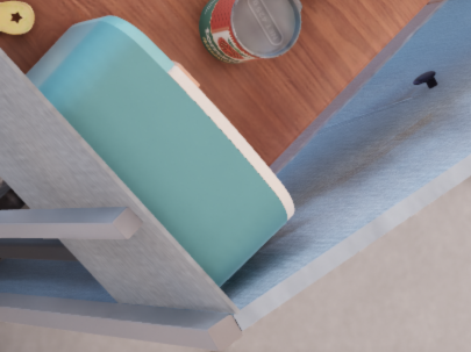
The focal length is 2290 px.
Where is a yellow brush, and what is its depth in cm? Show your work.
Position in the image: (16, 28)
Opposite edges: (17, 1), (17, 34)
Size in pixels = 34 − 1 = 33 px
Real size ≈ 2.9 cm
Distance = focal length × real size ÷ size in pixels = 2290 × 2.9 ÷ 33 = 201.2 cm
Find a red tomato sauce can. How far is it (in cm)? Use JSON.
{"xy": [225, 29], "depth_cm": 198.0}
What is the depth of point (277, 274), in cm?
187.5
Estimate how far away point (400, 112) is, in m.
2.247
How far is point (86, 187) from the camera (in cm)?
186.5
